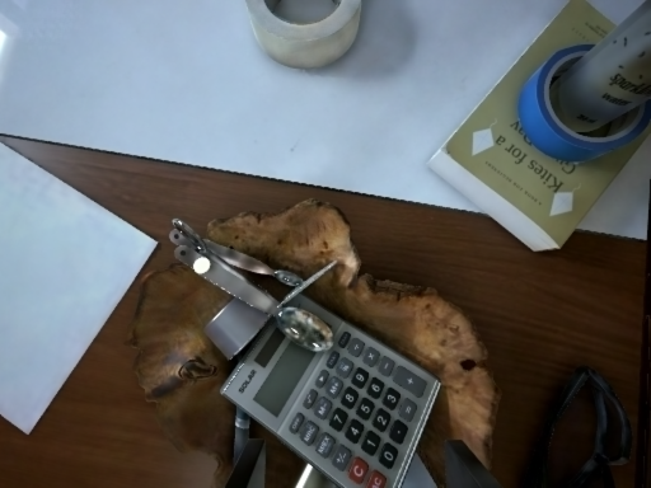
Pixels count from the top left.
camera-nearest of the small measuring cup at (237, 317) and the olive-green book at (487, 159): The small measuring cup.
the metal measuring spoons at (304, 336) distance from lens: 22.4 cm.
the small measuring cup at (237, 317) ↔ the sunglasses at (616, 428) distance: 33.8 cm.
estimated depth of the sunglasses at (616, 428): 24.7 cm.
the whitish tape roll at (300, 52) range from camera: 28.4 cm.
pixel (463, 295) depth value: 28.0 cm.
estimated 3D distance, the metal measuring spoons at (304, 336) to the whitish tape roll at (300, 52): 27.1 cm.
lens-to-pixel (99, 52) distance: 31.2 cm.
